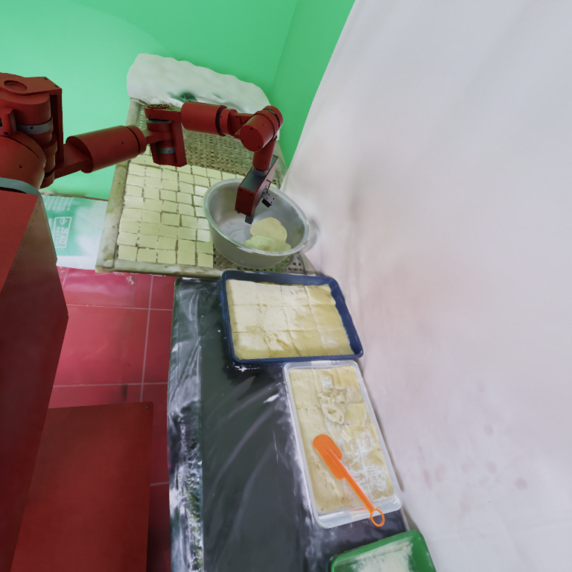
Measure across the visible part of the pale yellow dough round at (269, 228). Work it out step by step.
Real span ≈ 10.7 cm
Edges: (252, 225), (286, 231)
Apparent span = √((286 - 252)² + (231 - 225)²) = 35 px
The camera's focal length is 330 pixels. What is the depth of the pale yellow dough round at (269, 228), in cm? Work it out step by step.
Depth = focal length × real span / apparent span = 330 × 10.7 / 35 = 100.9 cm
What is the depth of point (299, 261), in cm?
99.4
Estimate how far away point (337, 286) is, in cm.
94.1
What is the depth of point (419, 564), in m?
0.59
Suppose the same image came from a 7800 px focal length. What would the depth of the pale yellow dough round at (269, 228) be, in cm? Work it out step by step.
Depth = focal length × real span / apparent span = 7800 × 10.7 / 35 = 2384.6 cm
